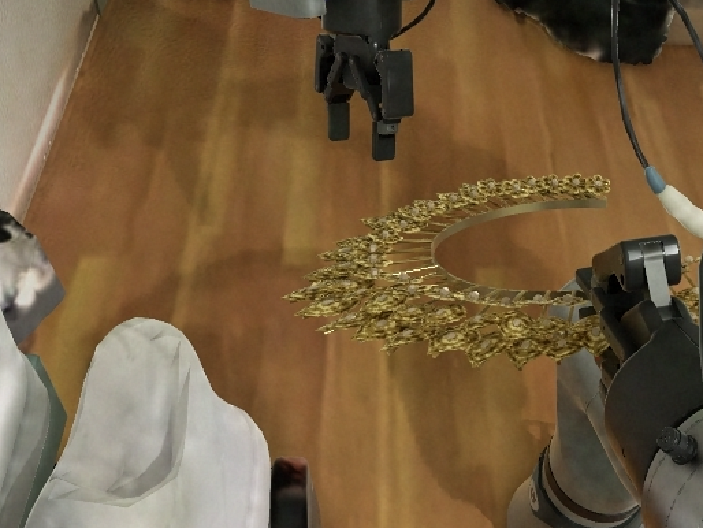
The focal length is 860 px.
Given the ornate gold jewelry located at (339, 297) and the spot at pixel (654, 439), return the one farther from the camera.
Answer:
the ornate gold jewelry located at (339, 297)
From this vantage point, how far off is the spot at pixel (74, 478)?
Answer:
41.9cm
Along the viewing direction, how far away is the spot at pixel (345, 130)?
Answer:
87.0cm
Could you figure out which of the spot at pixel (137, 380) and the spot at pixel (562, 387) is farther away?
Answer:
the spot at pixel (562, 387)
